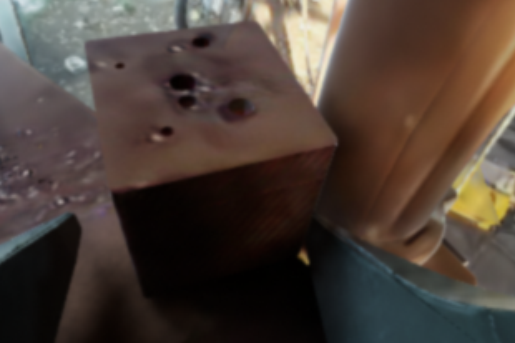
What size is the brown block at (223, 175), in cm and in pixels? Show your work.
True span ≈ 9.2 cm
Edge pixels: (199, 26), (240, 272)
Span in the image = √((240 - 199)² + (272 - 26)²) = 249 px
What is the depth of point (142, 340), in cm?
13.5
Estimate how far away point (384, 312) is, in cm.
9.1
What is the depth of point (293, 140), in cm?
11.0
